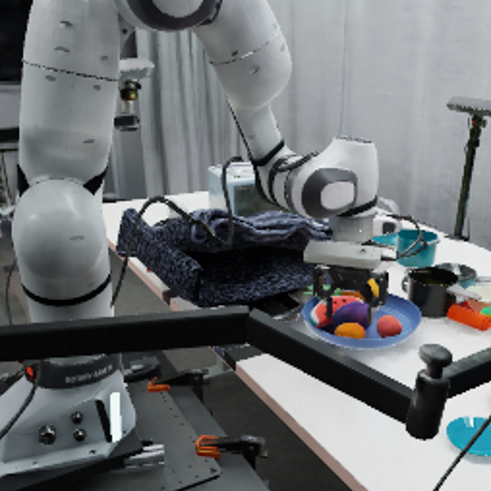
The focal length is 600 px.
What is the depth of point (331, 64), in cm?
250.6
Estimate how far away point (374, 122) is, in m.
2.403
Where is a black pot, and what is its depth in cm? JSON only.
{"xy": [433, 302], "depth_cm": 129.6}
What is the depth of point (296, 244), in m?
1.426
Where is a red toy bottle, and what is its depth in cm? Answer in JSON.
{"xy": [468, 319], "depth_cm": 127.0}
